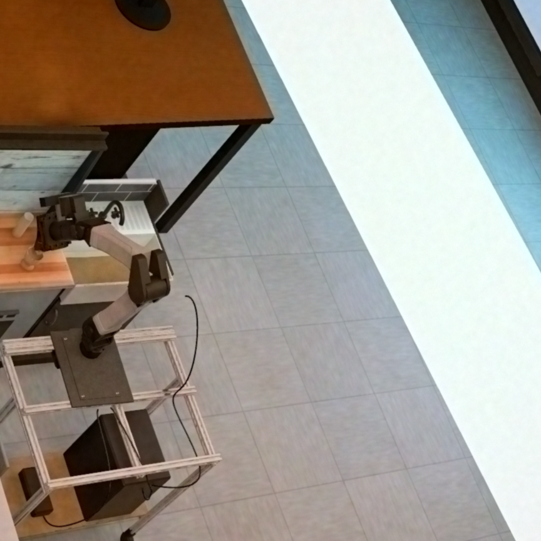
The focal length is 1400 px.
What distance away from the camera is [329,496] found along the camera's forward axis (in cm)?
479.3

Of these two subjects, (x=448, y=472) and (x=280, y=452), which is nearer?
(x=280, y=452)

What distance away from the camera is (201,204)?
5213 millimetres

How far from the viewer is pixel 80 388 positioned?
372.0cm

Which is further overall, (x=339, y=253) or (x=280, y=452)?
(x=339, y=253)

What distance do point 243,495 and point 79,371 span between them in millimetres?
1060

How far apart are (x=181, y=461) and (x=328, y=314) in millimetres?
1586

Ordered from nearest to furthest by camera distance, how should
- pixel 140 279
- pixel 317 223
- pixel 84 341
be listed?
pixel 140 279, pixel 84 341, pixel 317 223

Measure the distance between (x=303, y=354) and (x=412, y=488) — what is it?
2.026 ft

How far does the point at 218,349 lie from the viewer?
488.0 centimetres

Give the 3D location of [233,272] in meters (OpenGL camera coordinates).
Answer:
(-0.134, -0.006, -5.117)

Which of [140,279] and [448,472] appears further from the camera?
[448,472]

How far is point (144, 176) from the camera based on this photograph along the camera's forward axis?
16.850 ft

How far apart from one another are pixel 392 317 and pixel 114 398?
190.8 centimetres

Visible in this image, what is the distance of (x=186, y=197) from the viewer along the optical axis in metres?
4.866

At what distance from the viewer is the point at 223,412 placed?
4740 mm

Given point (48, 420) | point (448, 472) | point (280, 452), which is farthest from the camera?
point (448, 472)

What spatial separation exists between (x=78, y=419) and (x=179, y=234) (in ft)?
3.060

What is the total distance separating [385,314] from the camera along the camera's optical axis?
17.808ft

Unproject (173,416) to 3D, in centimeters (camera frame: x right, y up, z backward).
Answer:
(-31.9, -48.2, -462.0)

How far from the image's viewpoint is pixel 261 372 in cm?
492.9

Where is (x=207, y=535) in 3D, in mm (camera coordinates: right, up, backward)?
(-200, -841, -4441)

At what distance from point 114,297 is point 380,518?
135.5 cm
